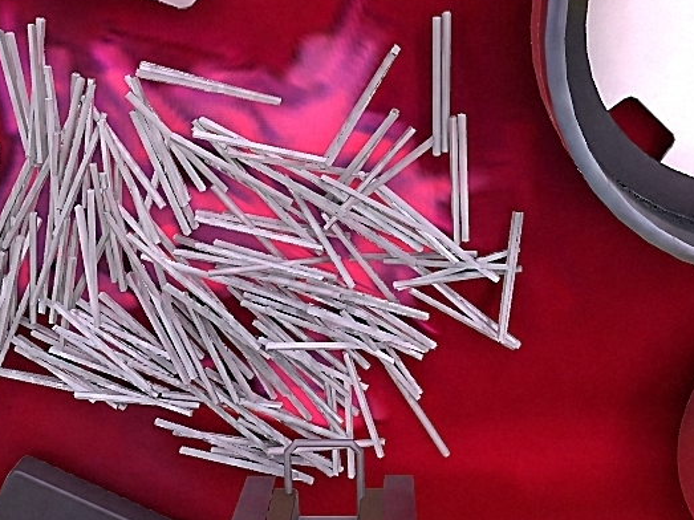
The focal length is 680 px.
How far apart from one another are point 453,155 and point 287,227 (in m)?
0.03

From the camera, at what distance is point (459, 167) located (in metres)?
0.12

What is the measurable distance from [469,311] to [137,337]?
0.06 metres

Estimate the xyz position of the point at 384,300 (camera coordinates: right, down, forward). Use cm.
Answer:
(0.7, 0.7, 12.4)

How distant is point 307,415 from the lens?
137 mm

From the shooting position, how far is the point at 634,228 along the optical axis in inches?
3.74

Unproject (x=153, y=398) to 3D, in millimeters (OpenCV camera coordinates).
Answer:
(-36, 25, 137)

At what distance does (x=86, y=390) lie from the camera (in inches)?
5.44

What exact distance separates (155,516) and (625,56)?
0.13 m

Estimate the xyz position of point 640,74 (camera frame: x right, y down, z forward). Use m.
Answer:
(0.047, -0.030, 0.103)

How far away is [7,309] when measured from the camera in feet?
0.43

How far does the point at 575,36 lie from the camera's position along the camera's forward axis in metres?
0.10

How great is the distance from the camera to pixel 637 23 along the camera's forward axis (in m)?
0.10

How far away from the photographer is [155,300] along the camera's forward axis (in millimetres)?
128

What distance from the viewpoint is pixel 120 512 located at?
0.15 metres

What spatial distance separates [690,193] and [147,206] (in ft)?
0.30
